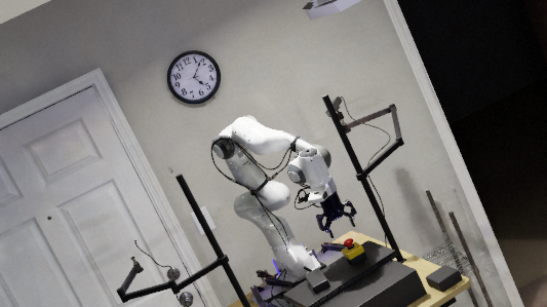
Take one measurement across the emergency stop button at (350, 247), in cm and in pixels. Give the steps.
Real size ≈ 9.9 cm
Edges: (347, 239), (358, 262)
Apparent size = √((358 - 347)² + (262 - 239)²) = 25 px
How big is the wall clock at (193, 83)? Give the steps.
Real size ≈ 24.6 cm
Edges: (193, 50), (193, 103)
Apparent size = 103 - 50 = 53 px
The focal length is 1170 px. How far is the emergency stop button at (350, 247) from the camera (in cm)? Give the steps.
Distance = focal length · real size / apparent size = 1170 · 9.9 / 25 = 463.3 cm
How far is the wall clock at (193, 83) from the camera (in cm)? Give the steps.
Distance = focal length · real size / apparent size = 1170 · 24.6 / 53 = 543.1 cm
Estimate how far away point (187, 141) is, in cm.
551.3
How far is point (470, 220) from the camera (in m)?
5.932
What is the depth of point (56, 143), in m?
5.385
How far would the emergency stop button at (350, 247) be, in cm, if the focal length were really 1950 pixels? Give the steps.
Distance = focal length · real size / apparent size = 1950 · 9.9 / 25 = 772.2 cm
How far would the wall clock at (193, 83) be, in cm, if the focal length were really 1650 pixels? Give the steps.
Distance = focal length · real size / apparent size = 1650 · 24.6 / 53 = 765.8 cm
